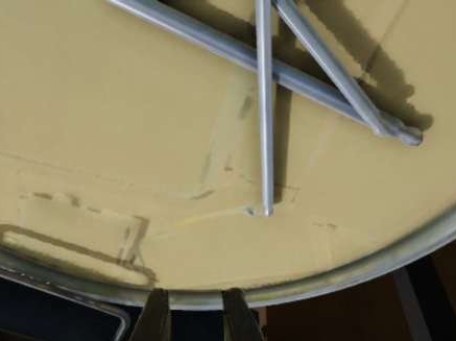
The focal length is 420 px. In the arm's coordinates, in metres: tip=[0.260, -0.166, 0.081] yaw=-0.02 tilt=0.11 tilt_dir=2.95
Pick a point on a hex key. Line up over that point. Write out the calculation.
Hex key: at (264, 18)
Going straight down, the gripper lands at: (221, 126)
Offset right in the picture ~ 0.017 m
Offset up in the picture ~ 0.057 m
Picture right, in the arm's axes = (cos(yaw), sin(yaw)) = (cos(-0.02), sin(-0.02)) = (1.000, -0.020)
Picture up, in the arm's axes = (-sin(yaw), cos(yaw)) = (0.020, 1.000)
Move = offset right * picture right + offset up * picture up = 0.017 * (1.000, -0.020) + 0.057 * (0.020, 1.000) = (0.018, 0.057) m
Target = tip + move = (0.260, -0.166) + (0.018, 0.057) = (0.278, -0.109) m
Length of the move = sqrt(0.018**2 + 0.057**2) = 0.060 m
Lined up before the move (within 0.02 m)? 0.060 >= 0.02, so no
